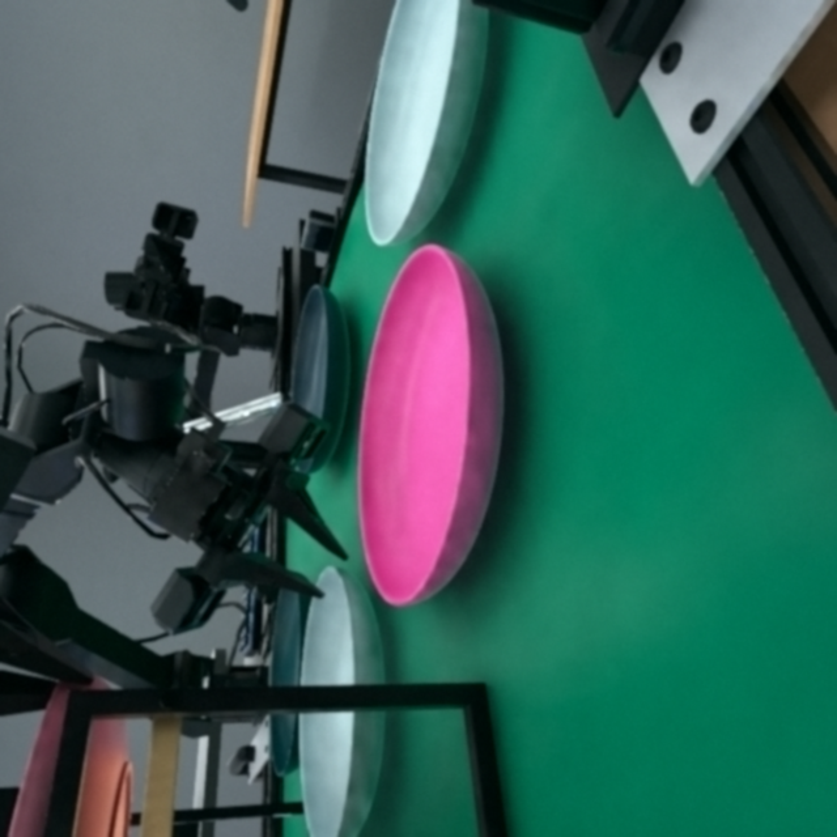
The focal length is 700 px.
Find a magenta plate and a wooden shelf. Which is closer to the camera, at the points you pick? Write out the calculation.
Magenta plate: pixel (449, 407), depth ≈ 40.0 cm
Wooden shelf: pixel (387, 695), depth ≈ 31.2 cm
Depths: 31.2 < 40.0
Closer to the camera: wooden shelf
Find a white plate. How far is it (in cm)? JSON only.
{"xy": [421, 123], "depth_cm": 51.3}
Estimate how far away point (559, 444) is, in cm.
28.8
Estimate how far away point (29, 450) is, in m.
0.292
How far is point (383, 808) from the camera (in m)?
0.463
